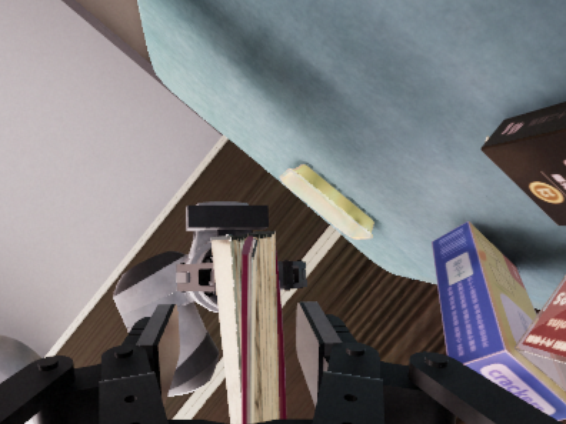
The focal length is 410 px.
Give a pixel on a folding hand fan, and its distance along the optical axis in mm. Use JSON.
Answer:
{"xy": [265, 371], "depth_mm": 230}

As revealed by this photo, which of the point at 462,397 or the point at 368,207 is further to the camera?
the point at 368,207

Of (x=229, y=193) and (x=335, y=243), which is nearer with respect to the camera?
(x=335, y=243)

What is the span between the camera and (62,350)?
4.222ft

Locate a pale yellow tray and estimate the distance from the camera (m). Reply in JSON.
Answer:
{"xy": [345, 210], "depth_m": 0.726}

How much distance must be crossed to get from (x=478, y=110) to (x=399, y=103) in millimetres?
75

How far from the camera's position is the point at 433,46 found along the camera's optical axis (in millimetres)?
328

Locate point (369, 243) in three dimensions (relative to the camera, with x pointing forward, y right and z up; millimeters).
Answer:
(894, 176, -70)

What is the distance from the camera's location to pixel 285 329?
45.26 inches

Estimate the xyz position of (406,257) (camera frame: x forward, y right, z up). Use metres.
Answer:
(0.805, 0.226, -0.090)

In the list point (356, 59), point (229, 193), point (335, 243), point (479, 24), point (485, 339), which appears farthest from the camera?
point (229, 193)

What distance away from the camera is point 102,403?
7.1cm

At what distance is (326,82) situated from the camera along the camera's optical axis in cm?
46.2

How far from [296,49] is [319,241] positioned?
0.85 metres

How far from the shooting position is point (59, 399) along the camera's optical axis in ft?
0.29

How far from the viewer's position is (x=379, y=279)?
43.38 inches

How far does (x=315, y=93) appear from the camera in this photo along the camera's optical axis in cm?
49.9

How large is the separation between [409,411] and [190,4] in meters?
0.53

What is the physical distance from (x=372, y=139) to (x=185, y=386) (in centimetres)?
37.1

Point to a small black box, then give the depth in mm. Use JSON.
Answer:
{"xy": [542, 150], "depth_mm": 299}
